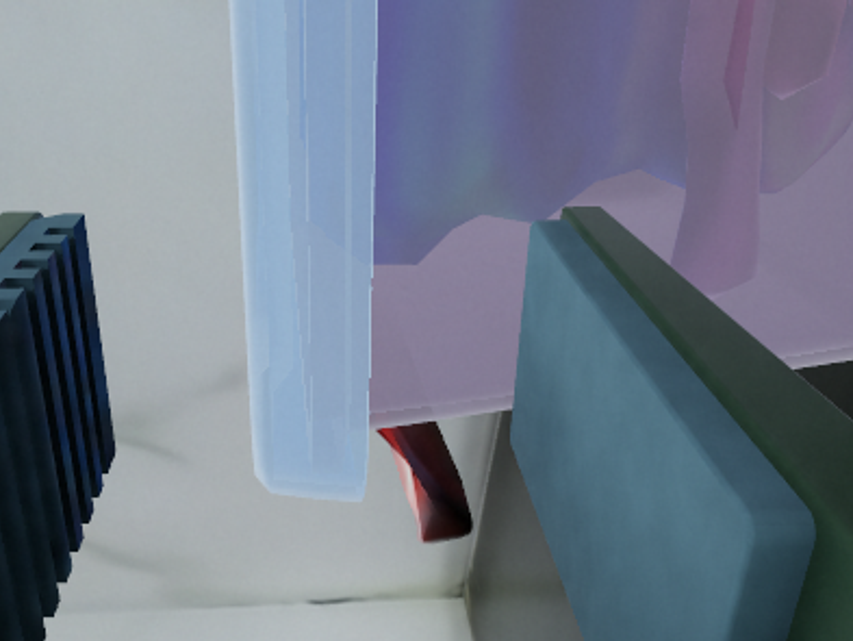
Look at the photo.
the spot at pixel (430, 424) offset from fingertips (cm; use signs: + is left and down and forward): [-2.2, 4.9, 7.0]
